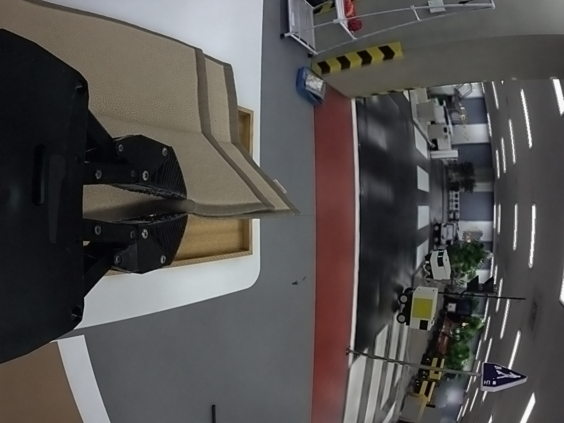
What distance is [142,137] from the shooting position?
12.7cm

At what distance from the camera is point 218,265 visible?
1.523 ft

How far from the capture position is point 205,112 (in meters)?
0.381

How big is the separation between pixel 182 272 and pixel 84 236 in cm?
34.1

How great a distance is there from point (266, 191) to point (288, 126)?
1.710 m

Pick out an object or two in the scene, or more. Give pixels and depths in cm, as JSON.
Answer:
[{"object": "rack", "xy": [345, 20], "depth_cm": 160.9}, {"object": "wooden tray wall", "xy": [249, 144], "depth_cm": 48.6}]

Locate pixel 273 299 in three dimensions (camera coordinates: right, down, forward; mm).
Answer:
(-57, 591, 1825)

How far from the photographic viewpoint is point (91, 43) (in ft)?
0.822

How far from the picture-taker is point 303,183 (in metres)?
2.104

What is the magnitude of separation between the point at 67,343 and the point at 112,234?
1.160m

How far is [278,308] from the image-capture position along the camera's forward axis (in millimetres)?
1867

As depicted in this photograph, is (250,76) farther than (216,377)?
No

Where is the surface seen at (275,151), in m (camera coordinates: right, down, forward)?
(-0.046, -0.399, 1.839)

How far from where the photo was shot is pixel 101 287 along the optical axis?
0.305m

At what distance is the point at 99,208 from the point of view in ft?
0.567

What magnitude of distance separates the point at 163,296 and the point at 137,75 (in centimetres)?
31.2

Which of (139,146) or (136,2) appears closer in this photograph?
(139,146)

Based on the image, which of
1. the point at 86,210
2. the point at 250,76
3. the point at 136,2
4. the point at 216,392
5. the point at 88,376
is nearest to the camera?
the point at 86,210
